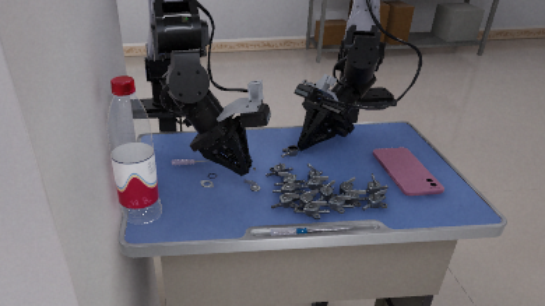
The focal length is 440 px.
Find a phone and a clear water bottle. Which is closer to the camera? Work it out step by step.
Phone: at (396, 162), depth ≈ 82.6 cm
Clear water bottle: at (140, 197), depth ≈ 67.1 cm
Compare the depths: 67.1 < 82.6
Answer: clear water bottle
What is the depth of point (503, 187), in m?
2.129
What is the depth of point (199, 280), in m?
0.746
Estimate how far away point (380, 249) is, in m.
0.730
